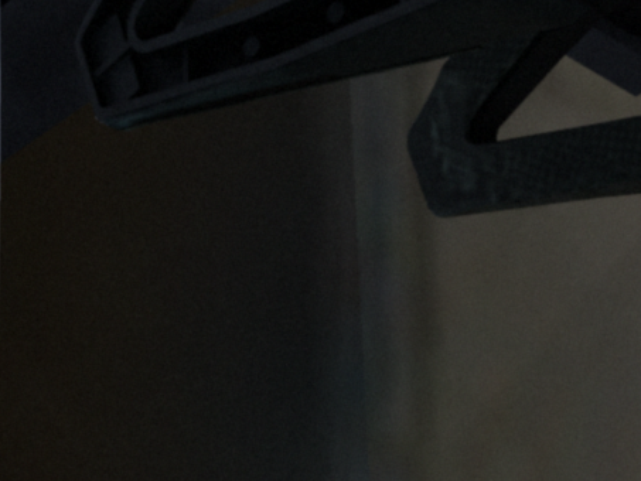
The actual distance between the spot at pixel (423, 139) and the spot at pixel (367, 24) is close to 0.10 meters.
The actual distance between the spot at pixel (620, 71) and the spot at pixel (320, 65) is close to 0.47 meters.
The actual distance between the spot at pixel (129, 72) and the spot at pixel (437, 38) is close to 0.05 meters.
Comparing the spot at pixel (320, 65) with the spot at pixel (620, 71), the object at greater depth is the spot at pixel (620, 71).
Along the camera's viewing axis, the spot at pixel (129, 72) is 0.48 meters out.
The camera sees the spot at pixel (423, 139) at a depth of 0.54 meters.
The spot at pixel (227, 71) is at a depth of 0.46 meters.
